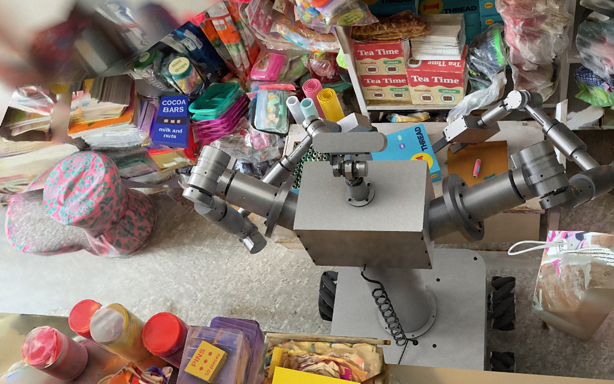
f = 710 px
> Of the spot at (340, 339) and the pink teal patterned cylinder at (98, 187), which has the smaller depth?
The spot at (340, 339)
> does the spot at (485, 128) sit further than 5ft away from the lens
Yes
> Checking: how far is the clear plastic pouch at (273, 118) from my camera right now? I need it in feet.
8.3ft
> I want to know how far the clear plastic pouch at (273, 118) is from the pink teal patterned cylinder at (98, 187). I need it in feet.
2.5ft
> What distance separates the spot at (19, 29) from the camera? I need it in feet.
9.4ft
> What is the depth value of the spot at (603, 185)? I need it in feet.
5.3ft
> whether the spot at (447, 321) is farther from the viewer than the spot at (385, 366)
Yes
